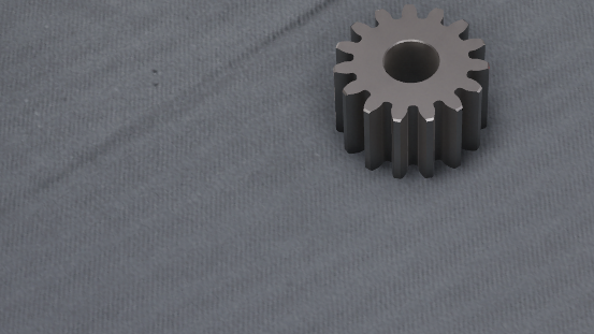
Question: Am I right that the silver planetary gear at pixel column 409, row 102 is wider than 3 in? (yes/no)
Answer: no

